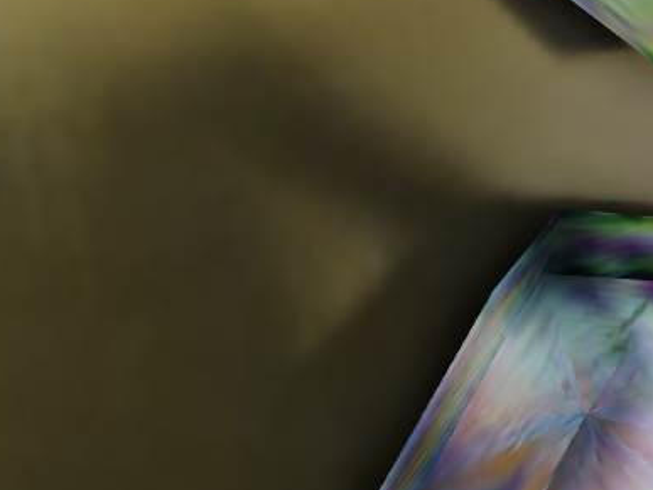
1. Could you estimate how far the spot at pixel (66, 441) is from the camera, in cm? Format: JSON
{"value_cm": 13.3}
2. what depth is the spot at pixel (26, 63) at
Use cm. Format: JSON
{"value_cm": 13.6}
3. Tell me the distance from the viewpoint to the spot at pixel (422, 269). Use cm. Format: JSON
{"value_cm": 13.2}
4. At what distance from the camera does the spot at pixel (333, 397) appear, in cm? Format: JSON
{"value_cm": 13.2}
